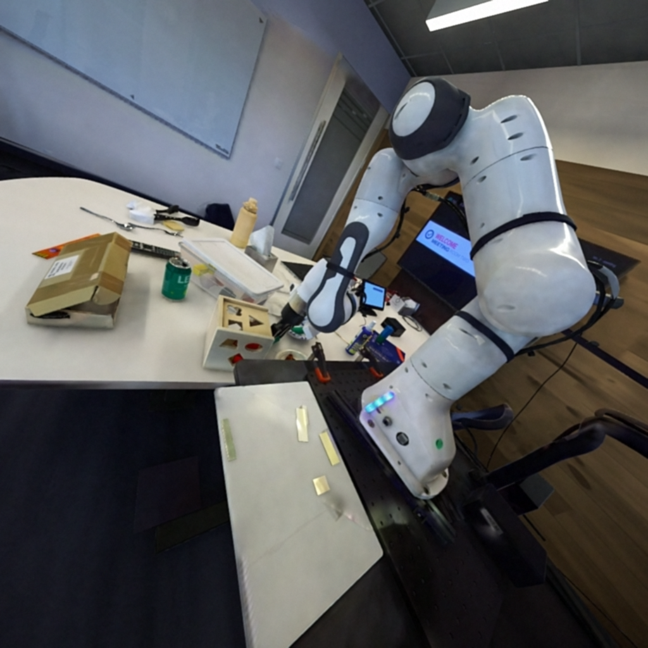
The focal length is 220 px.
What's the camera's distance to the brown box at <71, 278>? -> Approximately 46.2 centimeters.
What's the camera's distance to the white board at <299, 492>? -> Approximately 31.2 centimeters.
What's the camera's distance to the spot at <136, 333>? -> Approximately 53.4 centimeters.
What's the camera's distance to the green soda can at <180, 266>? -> Approximately 62.9 centimeters.
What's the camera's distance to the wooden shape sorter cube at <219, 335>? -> Approximately 50.3 centimeters.
